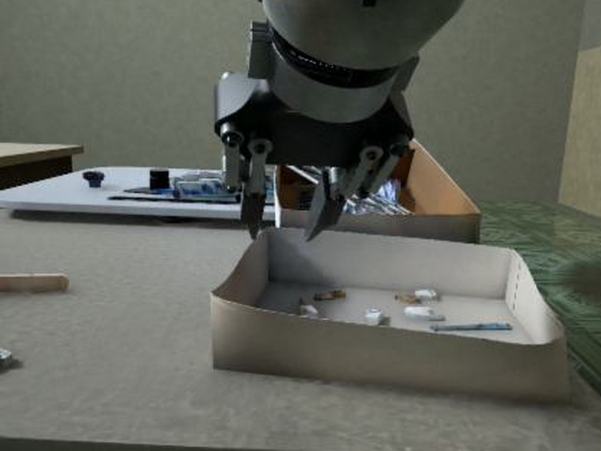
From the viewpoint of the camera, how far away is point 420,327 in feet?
1.249

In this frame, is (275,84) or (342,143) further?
(342,143)

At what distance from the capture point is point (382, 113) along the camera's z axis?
8.71 inches

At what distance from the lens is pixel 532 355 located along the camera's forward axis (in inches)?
10.52

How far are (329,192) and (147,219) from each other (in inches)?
19.41

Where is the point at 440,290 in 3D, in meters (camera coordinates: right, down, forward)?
(0.126, 0.058, 0.449)

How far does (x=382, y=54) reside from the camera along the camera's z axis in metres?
0.162

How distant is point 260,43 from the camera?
18.9 centimetres

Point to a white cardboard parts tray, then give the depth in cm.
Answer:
[257,317], 29.4 cm

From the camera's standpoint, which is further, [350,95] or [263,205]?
[263,205]

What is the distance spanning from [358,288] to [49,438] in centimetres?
27.4

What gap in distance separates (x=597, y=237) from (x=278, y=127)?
1921 mm

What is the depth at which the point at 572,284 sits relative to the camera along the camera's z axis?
1262 mm

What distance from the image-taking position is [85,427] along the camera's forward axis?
262 millimetres

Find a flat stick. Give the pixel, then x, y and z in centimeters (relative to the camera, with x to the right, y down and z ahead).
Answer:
(62, 284), at (-20.2, 5.0, 44.1)

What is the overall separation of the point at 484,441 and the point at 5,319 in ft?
1.118

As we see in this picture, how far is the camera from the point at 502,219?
2.069 m

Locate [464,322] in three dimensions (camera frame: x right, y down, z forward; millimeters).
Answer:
(130, 76, 393)
